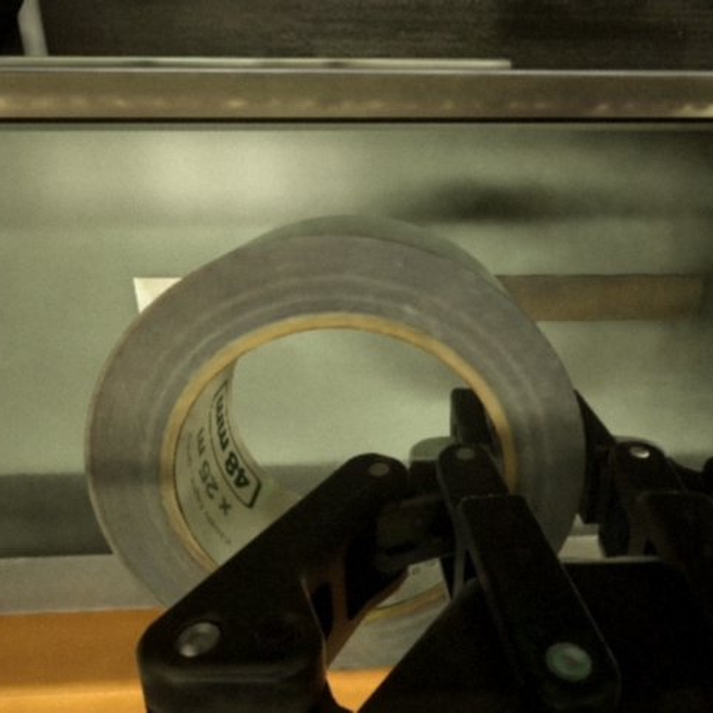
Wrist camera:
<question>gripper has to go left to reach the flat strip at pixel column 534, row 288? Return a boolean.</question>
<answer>False</answer>
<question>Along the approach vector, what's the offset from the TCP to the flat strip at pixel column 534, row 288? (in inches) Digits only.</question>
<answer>5.9</answer>
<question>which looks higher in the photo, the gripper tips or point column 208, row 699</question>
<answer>The gripper tips</answer>
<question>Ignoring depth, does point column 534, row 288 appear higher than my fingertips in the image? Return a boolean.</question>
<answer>True</answer>
